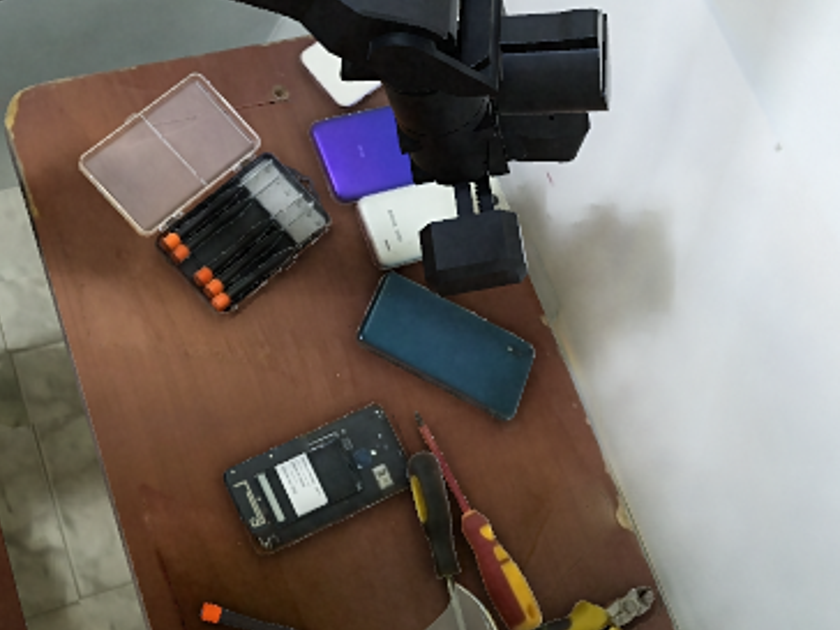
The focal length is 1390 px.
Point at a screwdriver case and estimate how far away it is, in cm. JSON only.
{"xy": [208, 135], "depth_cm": 115.6}
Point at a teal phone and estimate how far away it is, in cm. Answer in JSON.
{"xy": [393, 319], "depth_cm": 112.7}
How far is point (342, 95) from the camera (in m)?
1.20
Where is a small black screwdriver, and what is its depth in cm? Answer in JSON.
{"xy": [271, 628], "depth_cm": 100.2}
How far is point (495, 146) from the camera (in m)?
0.84
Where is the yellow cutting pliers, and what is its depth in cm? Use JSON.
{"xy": [587, 624], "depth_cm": 106.6}
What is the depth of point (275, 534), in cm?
103.2
